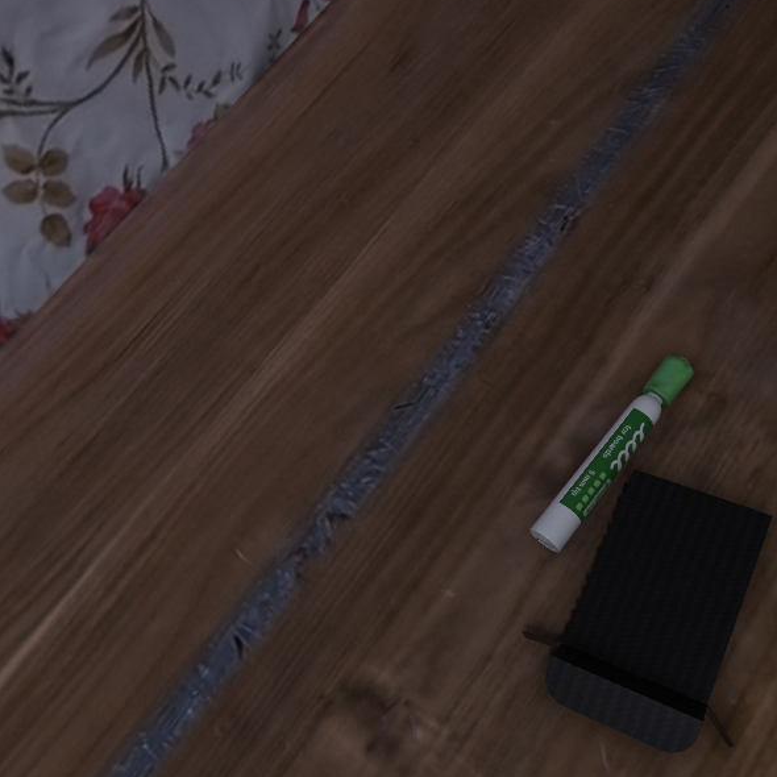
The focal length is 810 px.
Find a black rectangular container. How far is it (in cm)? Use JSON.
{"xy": [689, 551], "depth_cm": 37.6}
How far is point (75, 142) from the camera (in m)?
0.516
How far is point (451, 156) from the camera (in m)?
0.526
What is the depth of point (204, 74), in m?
0.558
